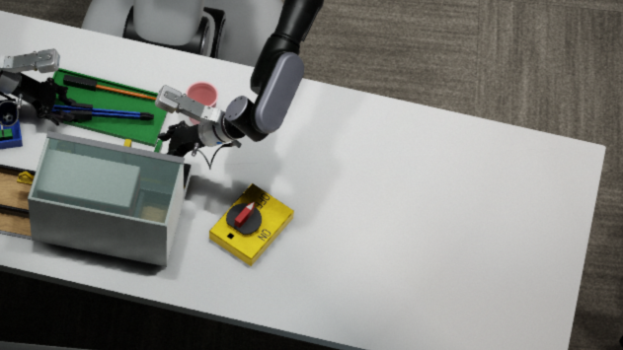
Kindly provide the distance between the pole located at 68,78 and the switch box located at 236,233.
Answer:
0.5 metres
The pole located at 68,78 — depth?
Answer:
4.6 metres
What's the distance from my viewpoint to the point at 214,24?
Answer:
5.2 metres
what is distance of the grey box located at 135,219 to the camera
Answer:
4.3 metres
How much distance separates the camera from the switch box located at 236,233?
Answer:
4.5 metres
